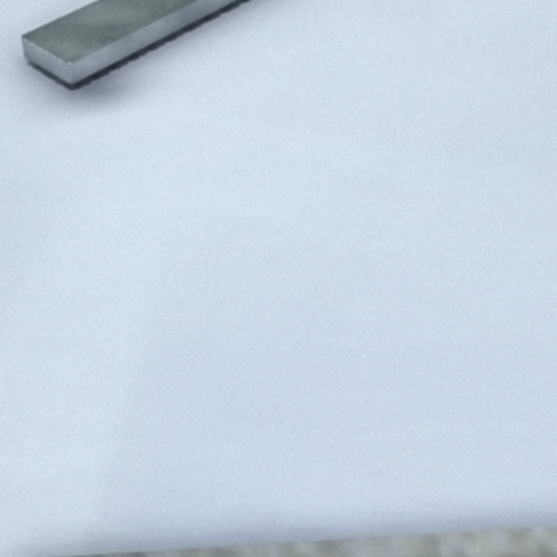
<question>From where the camera sits, does the surface at (464, 13) lie nearer than the surface at (511, 169)? Answer yes or no.</question>
<answer>no</answer>
<question>Is the metal bar @ (152, 17) nearer the camera than the surface at (306, 538) is? Answer yes or no.</question>
<answer>no</answer>
<question>Which is nearer to us in this shot, the surface at (223, 458) or the surface at (286, 146)?</question>
<answer>surface at (223, 458)</answer>
<question>Judging from the image, how far is the metal bar @ (152, 17) from the surface at (306, 538)? In cm, please.</question>
<answer>7.5</answer>
<question>Distance, the surface at (223, 458) to the surface at (511, 169)? In cm, please.</question>
<answer>5.0</answer>
